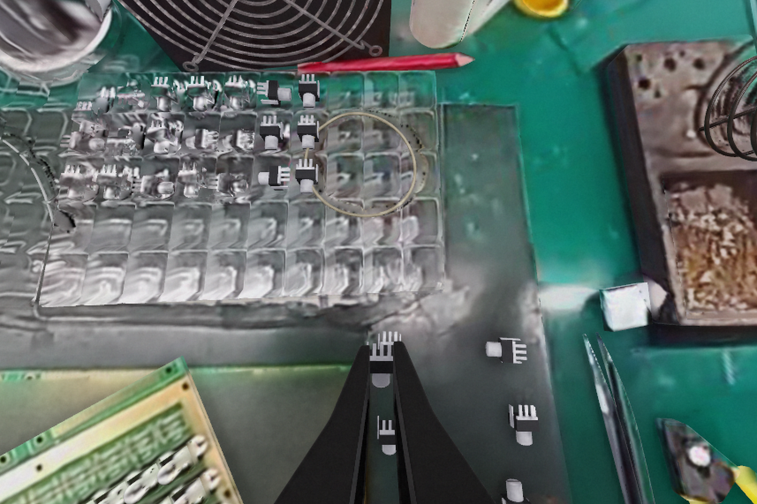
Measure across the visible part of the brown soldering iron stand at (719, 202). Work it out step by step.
Real size ≈ 15.8 cm
Opposite edges: (719, 36), (719, 325)
Size in pixels = 325 - 36 = 289 px
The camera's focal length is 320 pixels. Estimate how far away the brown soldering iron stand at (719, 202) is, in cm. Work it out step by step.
Depth = focal length * real size / size in pixels = 320 * 15.8 / 289 = 17.5 cm
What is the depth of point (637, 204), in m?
0.17
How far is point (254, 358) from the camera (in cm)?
15.4
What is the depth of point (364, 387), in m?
0.09
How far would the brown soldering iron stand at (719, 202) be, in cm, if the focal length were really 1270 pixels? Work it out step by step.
Depth = focal length * real size / size in pixels = 1270 * 15.8 / 289 = 69.4 cm
